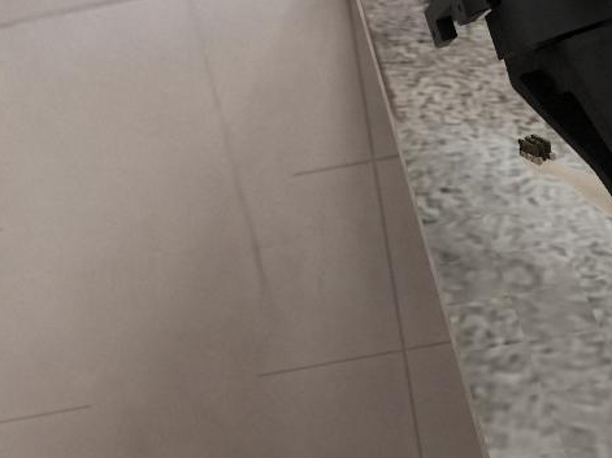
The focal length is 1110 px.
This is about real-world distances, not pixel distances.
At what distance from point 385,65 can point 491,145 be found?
12.9 cm

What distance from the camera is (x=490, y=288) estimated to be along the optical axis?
20.80 inches

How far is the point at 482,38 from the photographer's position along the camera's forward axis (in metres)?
0.738

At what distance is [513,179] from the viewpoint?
1.965 feet

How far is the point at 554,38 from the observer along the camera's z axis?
33.3 cm

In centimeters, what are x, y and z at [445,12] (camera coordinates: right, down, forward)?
(4.5, -7.0, 36.2)

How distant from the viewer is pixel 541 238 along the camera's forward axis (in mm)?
553

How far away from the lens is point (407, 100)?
0.688 metres

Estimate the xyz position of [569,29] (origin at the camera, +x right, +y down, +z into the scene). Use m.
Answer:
(0.078, -0.059, 0.329)

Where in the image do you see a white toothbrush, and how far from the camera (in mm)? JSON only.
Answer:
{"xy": [590, 183], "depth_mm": 427}

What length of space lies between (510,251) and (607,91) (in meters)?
0.221

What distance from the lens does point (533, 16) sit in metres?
0.328

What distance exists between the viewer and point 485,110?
66.2 cm
